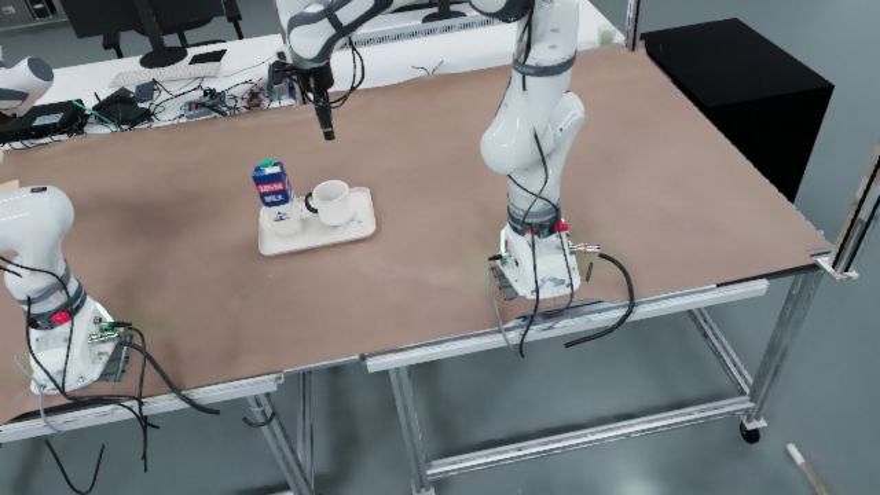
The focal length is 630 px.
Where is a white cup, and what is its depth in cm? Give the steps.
Location: (325, 197)
Endpoints: (324, 182), (331, 225)
Apparent size = sqrt((331 - 324)**2 + (225 - 182)**2) = 44 px
Real size ~ 12.0 cm
Distance = focal length * real size / apparent size = 630 * 12.0 / 44 = 171.8 cm
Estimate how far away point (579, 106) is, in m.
1.29
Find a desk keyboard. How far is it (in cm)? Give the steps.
Location: (195, 70)
Endpoints: (113, 80), (218, 69)
Apparent size = sqrt((218 - 113)**2 + (80 - 69)**2) = 106 px
Real size ~ 42.3 cm
Distance = focal length * real size / apparent size = 630 * 42.3 / 106 = 251.4 cm
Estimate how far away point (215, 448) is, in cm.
207.2
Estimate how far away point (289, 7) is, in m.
1.27
